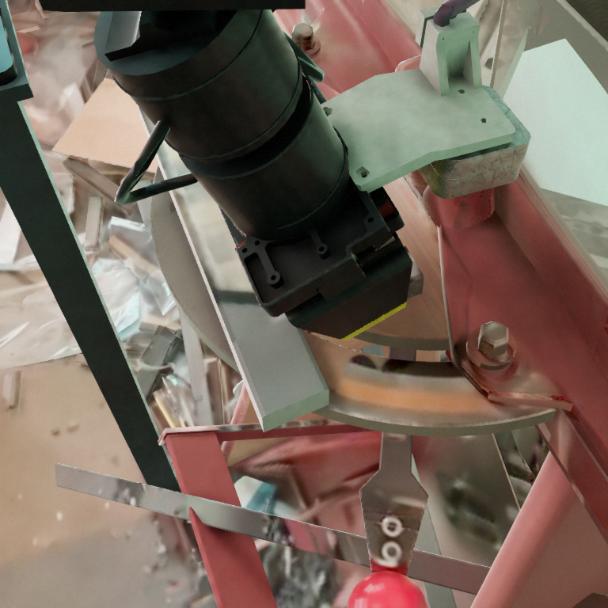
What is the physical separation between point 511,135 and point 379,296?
0.090 m

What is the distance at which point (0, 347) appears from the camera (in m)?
1.503

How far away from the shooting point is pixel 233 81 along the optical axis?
0.264 m

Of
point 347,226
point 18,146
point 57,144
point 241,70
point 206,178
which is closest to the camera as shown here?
point 241,70

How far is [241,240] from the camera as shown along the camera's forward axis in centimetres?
35.4

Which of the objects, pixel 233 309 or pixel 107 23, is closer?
pixel 107 23

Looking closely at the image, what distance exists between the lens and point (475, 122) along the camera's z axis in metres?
0.335

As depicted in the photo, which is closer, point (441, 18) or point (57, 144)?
point (441, 18)

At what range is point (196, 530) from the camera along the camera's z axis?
2.707 ft

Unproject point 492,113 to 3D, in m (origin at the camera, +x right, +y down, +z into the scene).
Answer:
(0.078, -0.079, 0.339)

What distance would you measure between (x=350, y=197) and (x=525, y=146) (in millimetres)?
77

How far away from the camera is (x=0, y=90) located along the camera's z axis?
556mm

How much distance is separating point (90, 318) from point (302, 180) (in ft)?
2.072

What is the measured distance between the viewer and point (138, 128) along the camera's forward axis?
5.360 ft

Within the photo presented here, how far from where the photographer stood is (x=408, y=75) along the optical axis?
13.91 inches

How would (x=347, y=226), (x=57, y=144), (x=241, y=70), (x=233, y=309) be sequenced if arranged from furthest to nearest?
(x=57, y=144) > (x=233, y=309) > (x=347, y=226) > (x=241, y=70)

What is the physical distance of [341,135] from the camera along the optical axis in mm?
345

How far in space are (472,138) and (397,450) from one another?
7.93 inches

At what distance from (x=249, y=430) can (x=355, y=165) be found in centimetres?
64.9

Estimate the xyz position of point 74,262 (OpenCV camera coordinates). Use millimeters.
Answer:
(-231, -42, 822)

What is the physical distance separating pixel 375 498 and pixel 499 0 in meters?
0.383

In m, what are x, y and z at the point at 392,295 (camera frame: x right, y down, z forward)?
(0.040, -0.004, 0.374)
